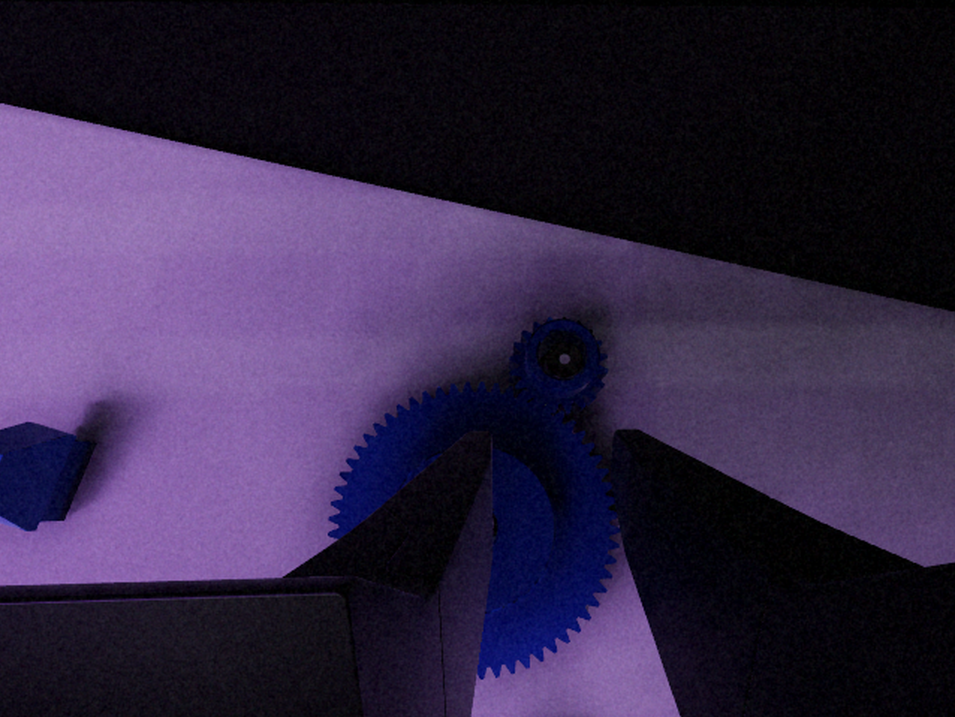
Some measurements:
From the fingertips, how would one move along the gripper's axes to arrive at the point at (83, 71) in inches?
4.7 inches left, 2.7 inches up and 3.7 inches forward
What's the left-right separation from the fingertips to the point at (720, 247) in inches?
2.0 inches right
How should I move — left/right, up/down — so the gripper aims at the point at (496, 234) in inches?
0.3 inches left and 1.2 inches up
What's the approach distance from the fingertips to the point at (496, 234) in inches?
2.4 inches
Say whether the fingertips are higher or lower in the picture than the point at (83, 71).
lower
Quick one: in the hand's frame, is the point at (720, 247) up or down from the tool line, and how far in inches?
1.0 inches up
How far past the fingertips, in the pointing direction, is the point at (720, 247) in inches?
2.6 inches
